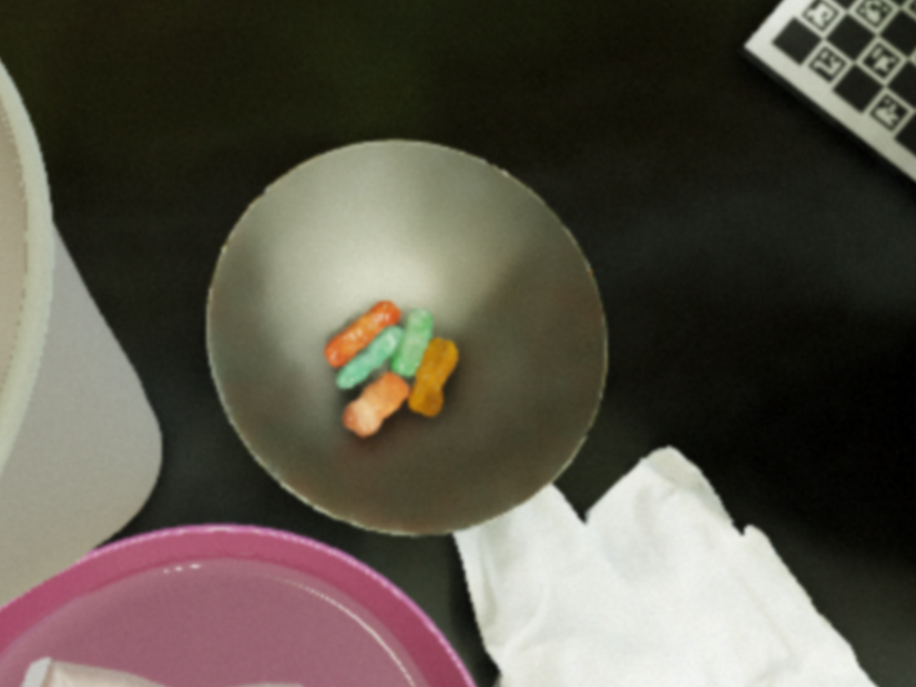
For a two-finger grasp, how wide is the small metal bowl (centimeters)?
12.7cm.

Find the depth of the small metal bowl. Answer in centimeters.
22.2cm.

